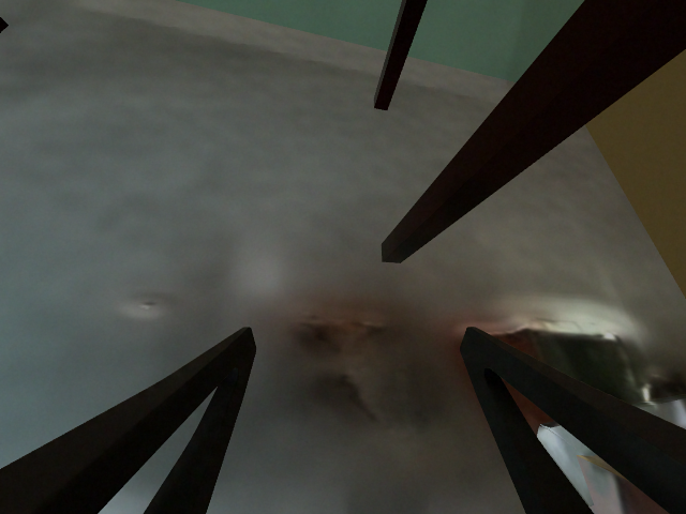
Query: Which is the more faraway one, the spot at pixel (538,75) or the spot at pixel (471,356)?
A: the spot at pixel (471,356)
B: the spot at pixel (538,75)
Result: B
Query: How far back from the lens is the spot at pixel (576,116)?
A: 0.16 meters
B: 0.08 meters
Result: A
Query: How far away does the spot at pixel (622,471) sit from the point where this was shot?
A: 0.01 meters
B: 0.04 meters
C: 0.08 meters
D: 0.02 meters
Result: B
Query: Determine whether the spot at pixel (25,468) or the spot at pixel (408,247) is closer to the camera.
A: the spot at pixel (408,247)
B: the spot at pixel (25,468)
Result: B
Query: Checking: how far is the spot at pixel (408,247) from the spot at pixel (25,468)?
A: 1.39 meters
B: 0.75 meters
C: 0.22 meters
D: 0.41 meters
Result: D
